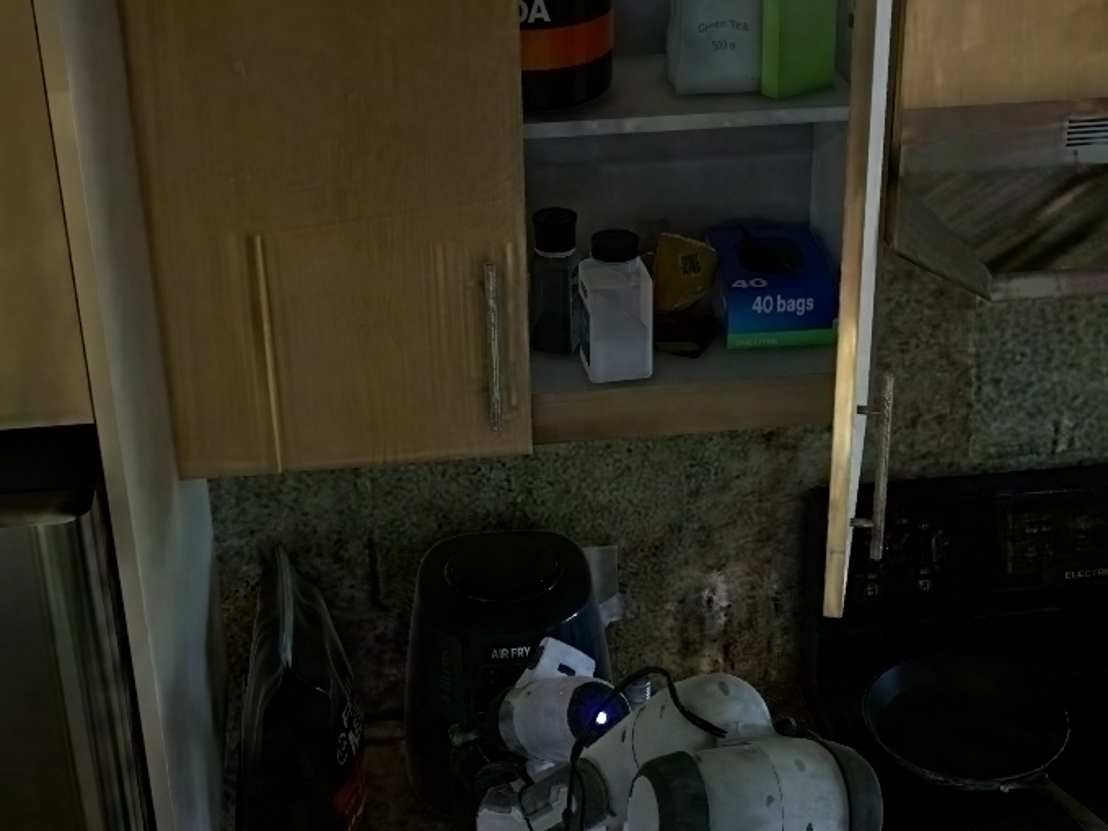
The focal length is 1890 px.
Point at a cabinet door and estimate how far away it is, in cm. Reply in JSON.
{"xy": [867, 181], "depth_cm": 169.3}
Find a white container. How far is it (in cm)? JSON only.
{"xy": [624, 303], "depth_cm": 216.5}
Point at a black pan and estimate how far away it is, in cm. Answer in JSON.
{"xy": [924, 707], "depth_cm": 259.3}
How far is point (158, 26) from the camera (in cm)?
191.5
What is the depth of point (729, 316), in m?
2.26
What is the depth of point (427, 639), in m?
2.40
